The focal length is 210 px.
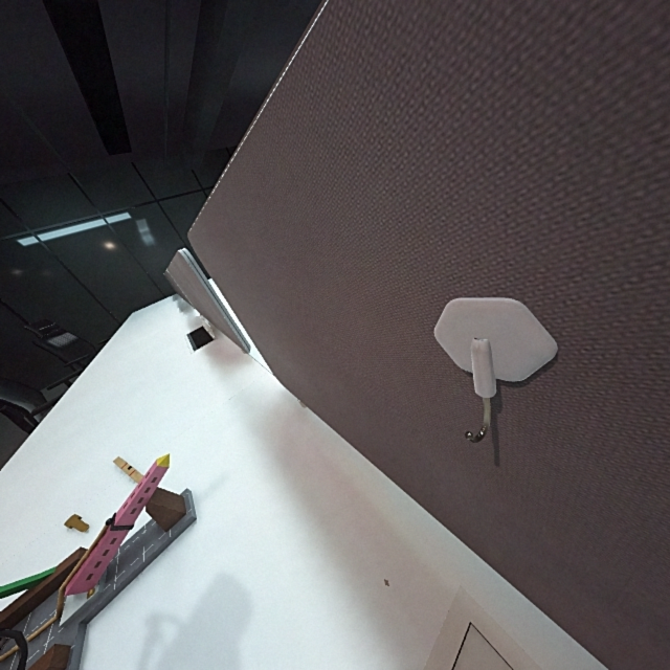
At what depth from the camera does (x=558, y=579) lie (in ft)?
0.372

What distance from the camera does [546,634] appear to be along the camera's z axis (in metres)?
0.153

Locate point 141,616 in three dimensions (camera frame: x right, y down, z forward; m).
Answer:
(-0.215, 0.313, 0.236)

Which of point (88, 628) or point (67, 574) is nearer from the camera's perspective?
point (88, 628)

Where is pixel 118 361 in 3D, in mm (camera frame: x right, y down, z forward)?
(-1205, 149, 1185)

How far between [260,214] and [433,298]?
113 millimetres

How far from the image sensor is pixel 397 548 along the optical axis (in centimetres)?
21.5

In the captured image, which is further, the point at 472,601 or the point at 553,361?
the point at 472,601

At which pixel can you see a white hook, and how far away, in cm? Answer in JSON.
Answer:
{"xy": [491, 349], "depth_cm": 6.5}

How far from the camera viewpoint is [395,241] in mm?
72

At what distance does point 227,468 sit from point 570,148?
0.471 m

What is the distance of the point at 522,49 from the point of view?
36mm

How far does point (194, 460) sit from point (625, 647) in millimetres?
511

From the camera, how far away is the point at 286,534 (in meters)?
0.255

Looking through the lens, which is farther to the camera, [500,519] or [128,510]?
[128,510]

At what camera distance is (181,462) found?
16.03 inches

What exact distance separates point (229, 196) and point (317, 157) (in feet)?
0.323

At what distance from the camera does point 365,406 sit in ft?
0.580
